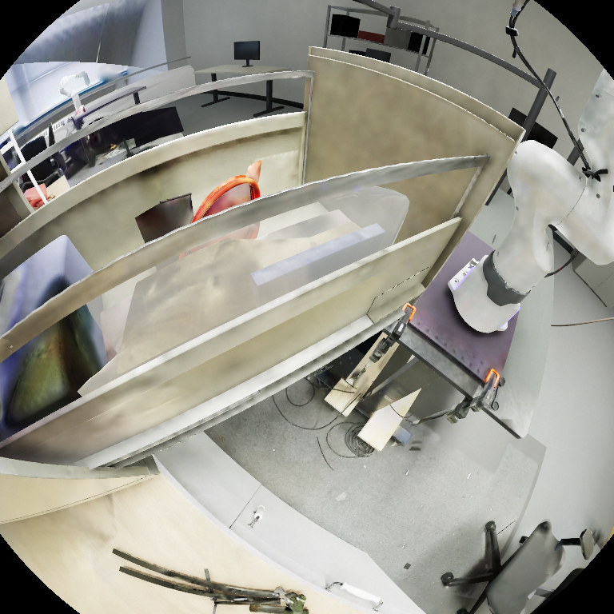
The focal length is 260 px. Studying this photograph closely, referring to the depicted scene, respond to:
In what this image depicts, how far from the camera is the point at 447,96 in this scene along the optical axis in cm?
18.0

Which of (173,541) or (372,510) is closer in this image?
(173,541)

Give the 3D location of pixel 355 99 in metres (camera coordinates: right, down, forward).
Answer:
(0.066, -0.283, 0.277)

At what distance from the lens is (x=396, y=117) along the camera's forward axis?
245mm

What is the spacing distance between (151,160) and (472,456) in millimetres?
1804

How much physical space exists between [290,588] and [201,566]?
151 mm

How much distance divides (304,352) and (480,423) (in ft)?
5.123

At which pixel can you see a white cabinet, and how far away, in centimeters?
[361,568], 54.7 centimeters

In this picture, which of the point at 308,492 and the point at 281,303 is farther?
the point at 308,492

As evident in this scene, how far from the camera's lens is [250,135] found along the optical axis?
358 millimetres

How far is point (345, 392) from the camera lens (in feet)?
3.874

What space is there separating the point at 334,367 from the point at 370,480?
2.040 ft

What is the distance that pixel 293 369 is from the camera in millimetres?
268

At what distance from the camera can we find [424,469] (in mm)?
1108

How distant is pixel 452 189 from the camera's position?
23.8 centimetres

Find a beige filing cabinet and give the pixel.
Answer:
(410,125)

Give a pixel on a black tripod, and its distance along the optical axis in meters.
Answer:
(294,600), 0.223 meters

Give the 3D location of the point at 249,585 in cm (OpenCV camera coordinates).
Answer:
(-9.3, 45.5, 24.8)

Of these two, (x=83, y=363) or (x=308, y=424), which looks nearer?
(x=83, y=363)

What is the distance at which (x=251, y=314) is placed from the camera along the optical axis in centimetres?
16.3
